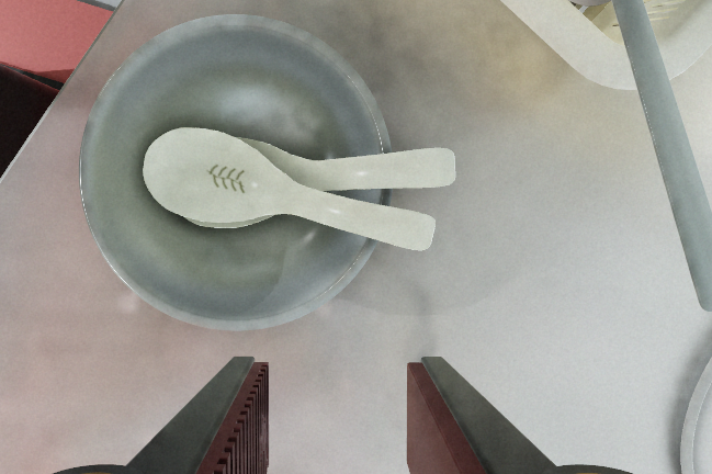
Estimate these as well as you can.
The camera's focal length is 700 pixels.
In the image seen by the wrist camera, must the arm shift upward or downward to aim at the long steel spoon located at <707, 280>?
up
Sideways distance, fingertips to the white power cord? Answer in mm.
right 217 millimetres
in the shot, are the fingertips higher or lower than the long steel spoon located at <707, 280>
lower
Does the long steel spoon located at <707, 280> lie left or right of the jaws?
right
